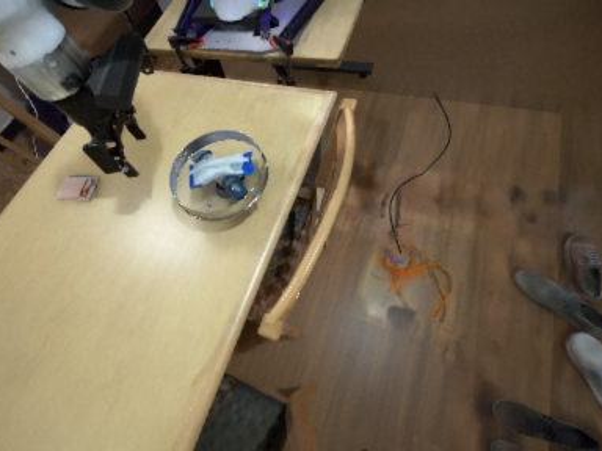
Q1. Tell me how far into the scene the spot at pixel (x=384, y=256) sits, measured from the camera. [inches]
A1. 50.7

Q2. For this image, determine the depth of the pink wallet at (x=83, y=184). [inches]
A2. 23.4

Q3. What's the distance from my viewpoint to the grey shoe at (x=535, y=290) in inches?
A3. 45.9

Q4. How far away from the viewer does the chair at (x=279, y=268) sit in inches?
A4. 32.5

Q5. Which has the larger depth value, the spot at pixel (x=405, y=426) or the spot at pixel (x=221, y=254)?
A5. spot at pixel (x=405, y=426)

